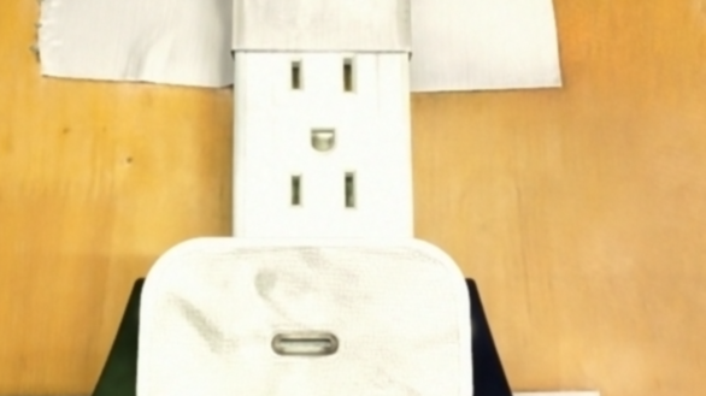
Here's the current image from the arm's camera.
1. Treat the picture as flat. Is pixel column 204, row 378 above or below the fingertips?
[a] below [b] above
[a]
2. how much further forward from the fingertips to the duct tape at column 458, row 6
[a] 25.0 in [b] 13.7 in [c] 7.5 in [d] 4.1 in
[d]
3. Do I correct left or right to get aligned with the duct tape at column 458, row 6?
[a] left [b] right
[b]
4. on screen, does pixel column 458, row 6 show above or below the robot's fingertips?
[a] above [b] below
[a]
